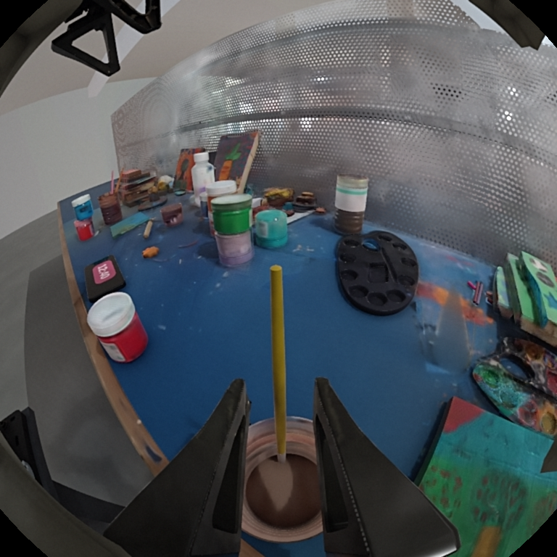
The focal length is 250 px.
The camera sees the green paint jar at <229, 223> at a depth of 36 cm.
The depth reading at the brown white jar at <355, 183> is 43 cm.
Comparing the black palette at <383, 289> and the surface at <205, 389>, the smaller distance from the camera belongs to the surface at <205, 389>.
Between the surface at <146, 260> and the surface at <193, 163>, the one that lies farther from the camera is the surface at <193, 163>.
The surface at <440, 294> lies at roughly 32 cm from the camera.
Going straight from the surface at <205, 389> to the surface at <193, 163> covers 87 cm.
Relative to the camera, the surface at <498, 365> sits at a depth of 19 cm.
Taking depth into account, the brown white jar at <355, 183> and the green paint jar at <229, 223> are 25 cm apart.
